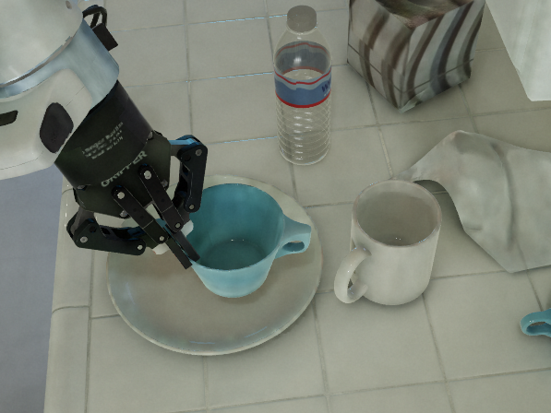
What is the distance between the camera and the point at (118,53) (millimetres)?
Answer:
1053 mm
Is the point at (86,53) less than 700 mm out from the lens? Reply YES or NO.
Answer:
YES
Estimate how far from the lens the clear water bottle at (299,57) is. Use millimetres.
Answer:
794 mm
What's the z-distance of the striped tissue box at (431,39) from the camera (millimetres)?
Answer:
894 mm
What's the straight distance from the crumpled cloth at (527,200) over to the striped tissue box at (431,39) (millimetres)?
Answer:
209 mm
